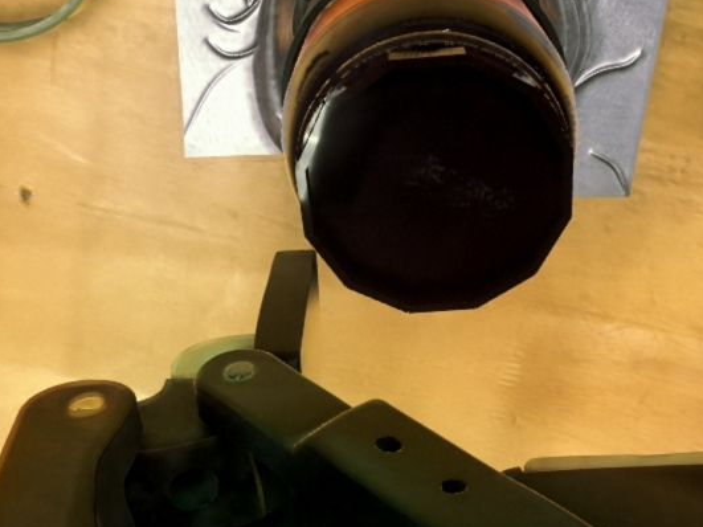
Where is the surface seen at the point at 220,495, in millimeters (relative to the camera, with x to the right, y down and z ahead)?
(-17, 30, 112)

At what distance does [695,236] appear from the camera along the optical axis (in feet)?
1.07

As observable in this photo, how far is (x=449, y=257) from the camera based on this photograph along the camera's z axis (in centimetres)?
19.4

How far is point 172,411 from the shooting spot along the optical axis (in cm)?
11.3

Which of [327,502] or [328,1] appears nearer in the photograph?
[327,502]

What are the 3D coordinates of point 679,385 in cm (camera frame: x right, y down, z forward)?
(13.7, 5.1, 35.4)

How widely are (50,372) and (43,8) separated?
149 millimetres

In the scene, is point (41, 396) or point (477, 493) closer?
point (477, 493)

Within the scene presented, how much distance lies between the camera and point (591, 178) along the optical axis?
317mm

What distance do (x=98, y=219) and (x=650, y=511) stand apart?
0.919 ft

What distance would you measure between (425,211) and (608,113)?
0.15 m

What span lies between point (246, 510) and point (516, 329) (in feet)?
0.81

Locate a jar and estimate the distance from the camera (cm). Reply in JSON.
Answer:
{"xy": [470, 111], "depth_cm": 17.8}

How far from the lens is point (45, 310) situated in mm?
351

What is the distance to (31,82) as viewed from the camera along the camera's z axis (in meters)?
0.31

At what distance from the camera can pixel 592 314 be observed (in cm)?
34.1

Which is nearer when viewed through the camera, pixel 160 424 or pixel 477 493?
pixel 477 493

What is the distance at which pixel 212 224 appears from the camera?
1.089 ft
